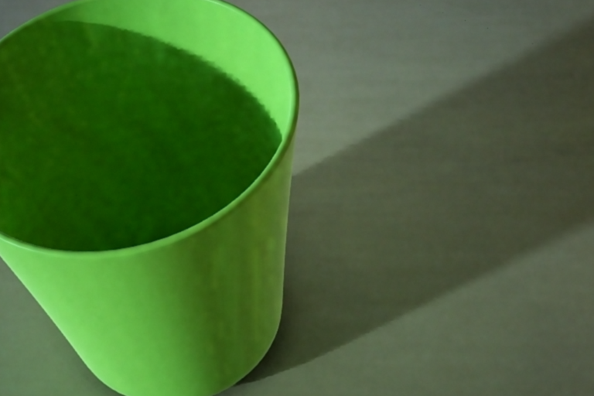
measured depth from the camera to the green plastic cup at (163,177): 28.0 cm
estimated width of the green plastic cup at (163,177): 7.3 cm
